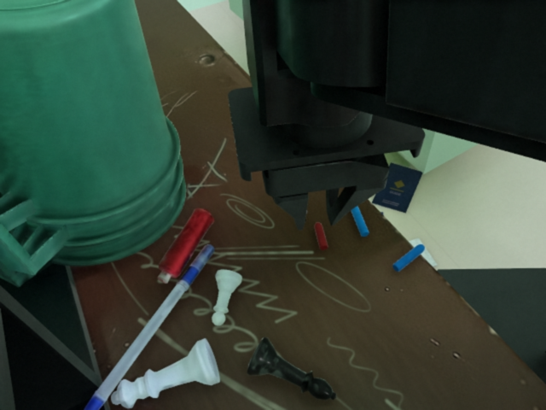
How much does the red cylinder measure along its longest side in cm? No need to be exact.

7 cm

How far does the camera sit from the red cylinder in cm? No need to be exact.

36 cm

